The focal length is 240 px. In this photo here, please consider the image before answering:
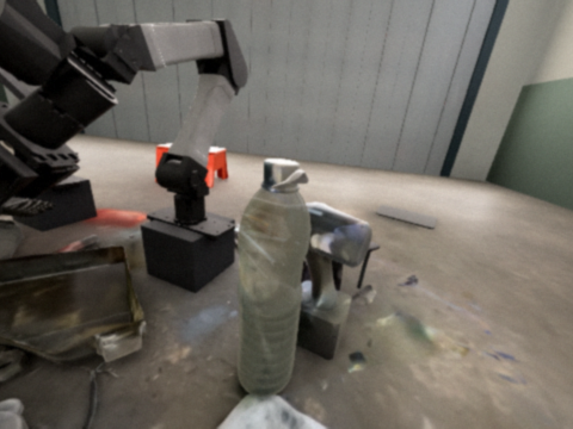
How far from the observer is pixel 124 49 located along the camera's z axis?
0.332 meters

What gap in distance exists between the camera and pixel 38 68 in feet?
0.908

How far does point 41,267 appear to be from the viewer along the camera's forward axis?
1.756 ft

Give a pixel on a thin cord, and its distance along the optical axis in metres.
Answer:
[91,405], 0.326 metres

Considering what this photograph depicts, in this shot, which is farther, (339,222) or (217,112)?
(217,112)

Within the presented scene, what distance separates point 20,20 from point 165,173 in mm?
258

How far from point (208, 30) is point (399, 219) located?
96.4cm

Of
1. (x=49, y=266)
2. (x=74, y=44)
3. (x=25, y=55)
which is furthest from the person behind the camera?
(x=49, y=266)

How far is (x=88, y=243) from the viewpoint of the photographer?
2.198 ft

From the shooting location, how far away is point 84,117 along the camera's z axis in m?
0.333

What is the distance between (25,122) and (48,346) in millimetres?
319

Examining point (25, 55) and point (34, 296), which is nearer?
point (25, 55)

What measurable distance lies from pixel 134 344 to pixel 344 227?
0.362 meters

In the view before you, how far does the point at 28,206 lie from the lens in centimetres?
35.6

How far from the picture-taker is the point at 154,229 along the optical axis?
1.733 feet

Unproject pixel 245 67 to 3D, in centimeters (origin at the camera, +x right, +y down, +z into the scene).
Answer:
(-8.6, -33.5, 55.6)

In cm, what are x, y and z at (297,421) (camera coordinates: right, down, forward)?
(1.9, 27.1, 31.1)

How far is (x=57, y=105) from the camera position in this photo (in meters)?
0.314

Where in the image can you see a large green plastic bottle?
(285, 218)
